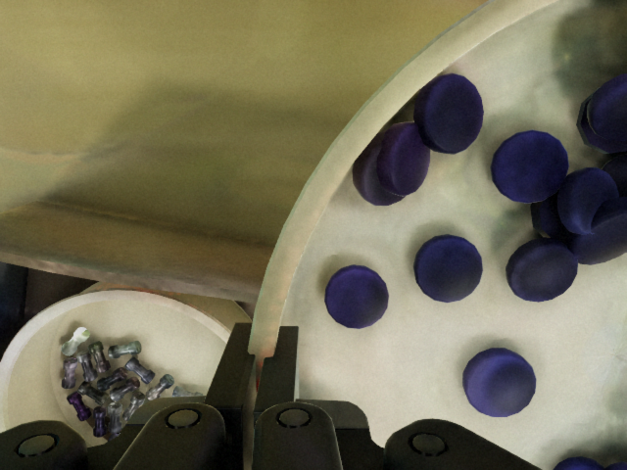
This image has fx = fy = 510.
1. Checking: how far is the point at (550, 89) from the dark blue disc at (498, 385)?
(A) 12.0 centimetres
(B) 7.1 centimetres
B
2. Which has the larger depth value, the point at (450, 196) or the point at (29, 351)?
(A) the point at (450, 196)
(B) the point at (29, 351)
B
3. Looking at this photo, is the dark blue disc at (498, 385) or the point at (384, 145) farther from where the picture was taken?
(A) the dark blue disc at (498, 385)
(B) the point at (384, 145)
A
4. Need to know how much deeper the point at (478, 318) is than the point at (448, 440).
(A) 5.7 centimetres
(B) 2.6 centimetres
A
